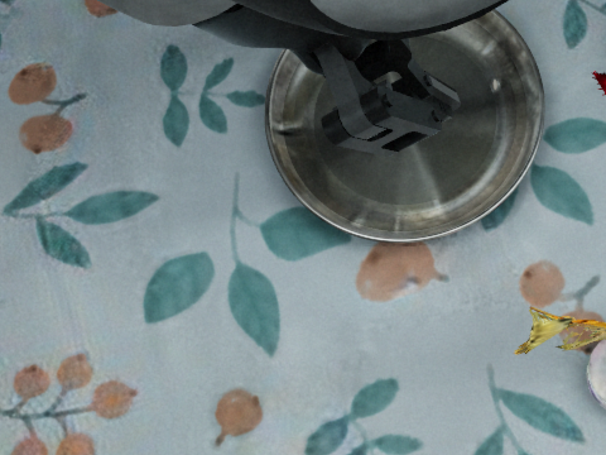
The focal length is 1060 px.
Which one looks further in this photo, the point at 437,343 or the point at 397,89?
the point at 437,343

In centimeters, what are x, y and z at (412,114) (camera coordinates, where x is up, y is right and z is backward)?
(4.2, 4.1, -39.6)

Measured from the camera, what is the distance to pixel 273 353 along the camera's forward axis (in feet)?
1.673

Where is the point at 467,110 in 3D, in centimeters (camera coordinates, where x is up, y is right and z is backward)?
(5.9, 8.3, -53.1)

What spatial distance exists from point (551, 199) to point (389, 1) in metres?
0.349

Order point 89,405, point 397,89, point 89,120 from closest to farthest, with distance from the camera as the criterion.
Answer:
point 397,89 → point 89,405 → point 89,120

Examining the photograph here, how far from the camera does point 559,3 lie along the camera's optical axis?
1.785 ft

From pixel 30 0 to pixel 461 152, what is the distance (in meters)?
0.247

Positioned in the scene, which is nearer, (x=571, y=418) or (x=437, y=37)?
(x=571, y=418)

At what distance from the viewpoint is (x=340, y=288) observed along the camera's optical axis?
1.690 ft

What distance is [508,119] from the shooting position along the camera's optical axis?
52.7cm

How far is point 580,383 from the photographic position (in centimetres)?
48.7

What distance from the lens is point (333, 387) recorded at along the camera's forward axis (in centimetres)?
50.1

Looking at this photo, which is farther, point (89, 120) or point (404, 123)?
point (89, 120)

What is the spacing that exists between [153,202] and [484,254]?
16.8 cm

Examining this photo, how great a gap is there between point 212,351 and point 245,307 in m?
0.027

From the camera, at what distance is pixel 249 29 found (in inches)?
14.01

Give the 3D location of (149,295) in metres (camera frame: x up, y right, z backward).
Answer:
(-0.033, -0.076, -0.527)

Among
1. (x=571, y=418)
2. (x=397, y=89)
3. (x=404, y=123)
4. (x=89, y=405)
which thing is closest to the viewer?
(x=404, y=123)

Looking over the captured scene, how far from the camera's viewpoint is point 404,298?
0.510 metres

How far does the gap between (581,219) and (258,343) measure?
16.8cm

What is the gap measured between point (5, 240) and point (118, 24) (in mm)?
129

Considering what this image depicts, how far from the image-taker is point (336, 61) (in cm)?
38.2
